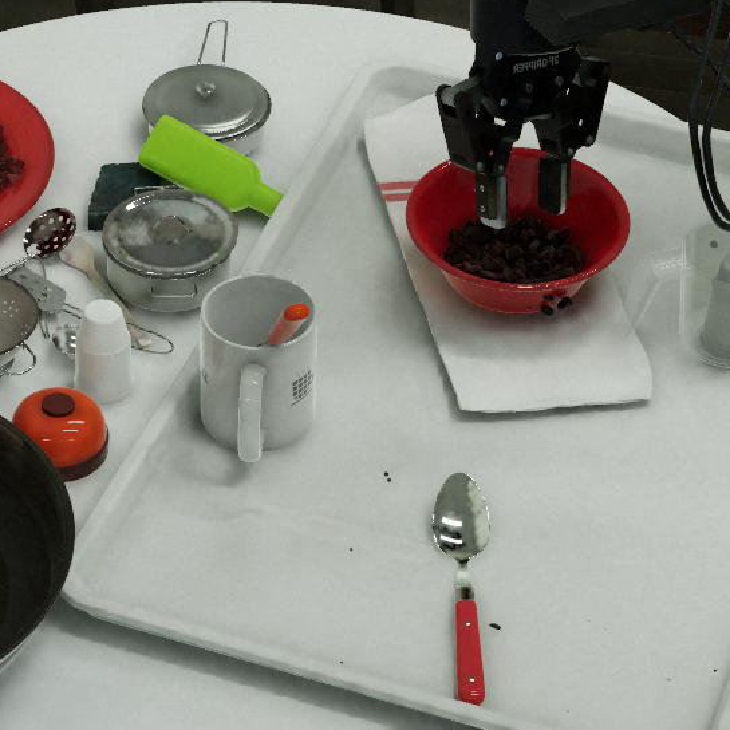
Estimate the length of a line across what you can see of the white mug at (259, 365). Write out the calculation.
Real size ~ 13.4 cm
Edges: (259, 273), (259, 458)
Size in the image = 458 - 273 = 185 px
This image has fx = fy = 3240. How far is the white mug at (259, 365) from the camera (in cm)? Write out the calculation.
Distance = focal length * real size / size in the image = 3240 * 13.4 / 185 = 234.7 cm
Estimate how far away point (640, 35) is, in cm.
389.4
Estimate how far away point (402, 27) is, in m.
2.649
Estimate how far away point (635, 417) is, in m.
2.274
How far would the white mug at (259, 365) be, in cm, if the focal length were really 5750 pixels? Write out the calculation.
Distance = focal length * real size / size in the image = 5750 * 13.4 / 185 = 416.5 cm
